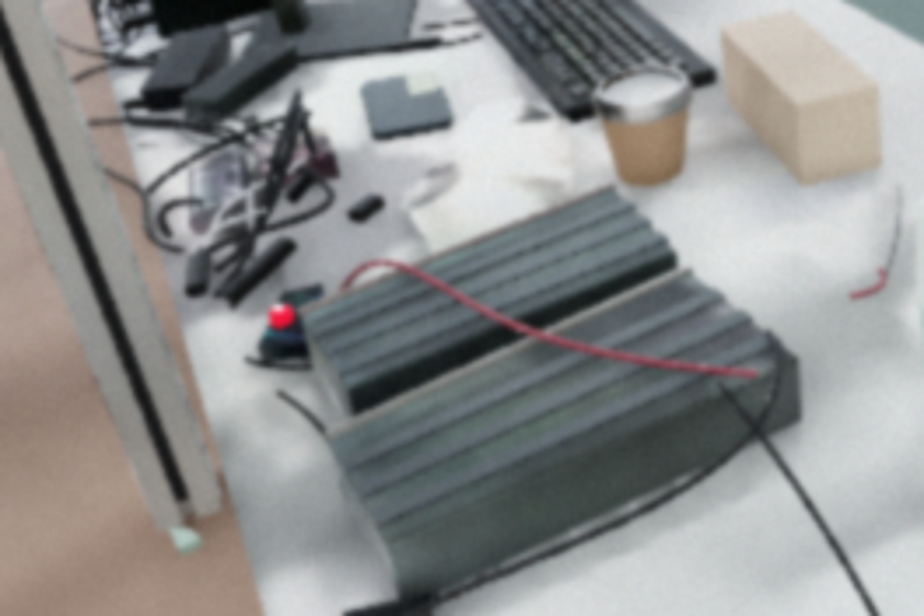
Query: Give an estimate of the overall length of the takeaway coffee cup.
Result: 3.9 in.
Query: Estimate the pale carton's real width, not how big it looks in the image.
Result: 4.0 in.
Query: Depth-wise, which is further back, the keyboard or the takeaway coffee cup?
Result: The keyboard.
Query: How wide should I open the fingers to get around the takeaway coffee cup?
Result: 2.6 in.
